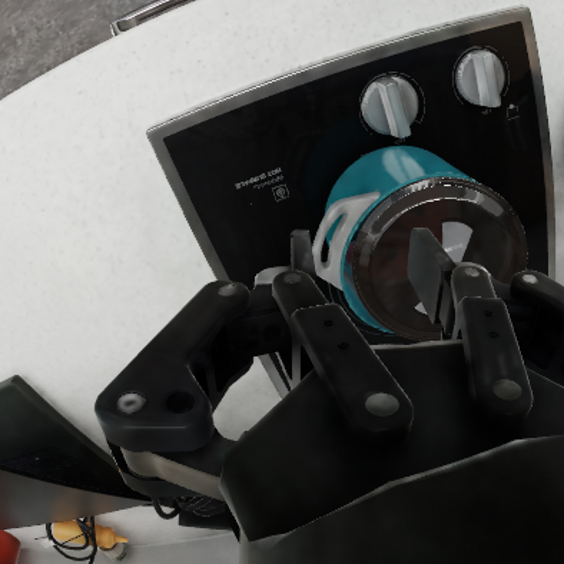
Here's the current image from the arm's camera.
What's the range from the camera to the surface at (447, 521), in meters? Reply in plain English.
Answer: The surface at (447, 521) lies at roughly 0.038 meters from the camera.
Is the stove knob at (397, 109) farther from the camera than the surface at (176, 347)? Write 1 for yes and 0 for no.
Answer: 1
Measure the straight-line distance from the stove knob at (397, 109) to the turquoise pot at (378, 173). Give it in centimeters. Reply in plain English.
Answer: The segment joining the stove knob at (397, 109) and the turquoise pot at (378, 173) has a length of 5.1 centimeters.
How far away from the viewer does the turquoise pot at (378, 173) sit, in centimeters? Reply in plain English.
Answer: The distance from the camera to the turquoise pot at (378, 173) is 25.4 centimeters.
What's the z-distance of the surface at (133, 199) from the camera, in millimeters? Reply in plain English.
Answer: Relative to the camera, the surface at (133, 199) sits at a depth of 308 millimeters.
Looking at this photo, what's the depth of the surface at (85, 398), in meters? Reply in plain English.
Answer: The distance from the camera to the surface at (85, 398) is 0.416 meters.
